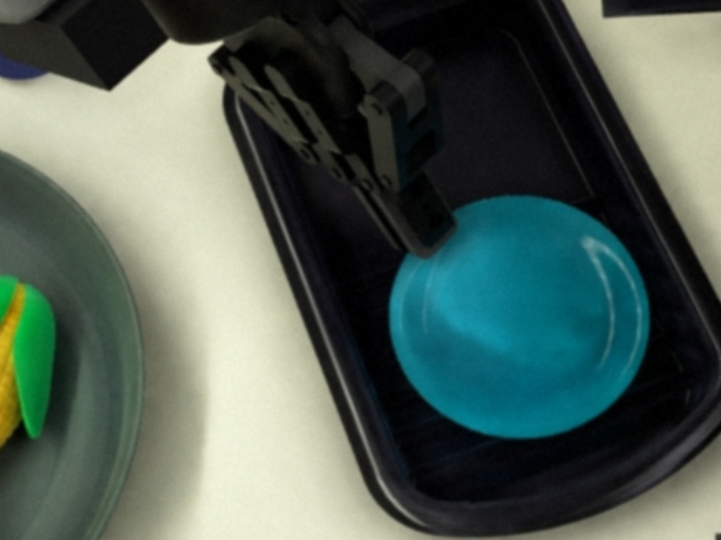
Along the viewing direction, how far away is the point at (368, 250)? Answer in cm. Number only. 62.0
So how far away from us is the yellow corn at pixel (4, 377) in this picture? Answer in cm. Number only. 57.4
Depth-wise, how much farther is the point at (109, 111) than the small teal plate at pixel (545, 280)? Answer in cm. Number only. 8.8
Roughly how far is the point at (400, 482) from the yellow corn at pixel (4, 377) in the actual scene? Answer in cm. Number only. 15.9
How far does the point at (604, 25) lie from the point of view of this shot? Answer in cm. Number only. 66.2
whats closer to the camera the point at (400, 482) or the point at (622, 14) point at (400, 482)
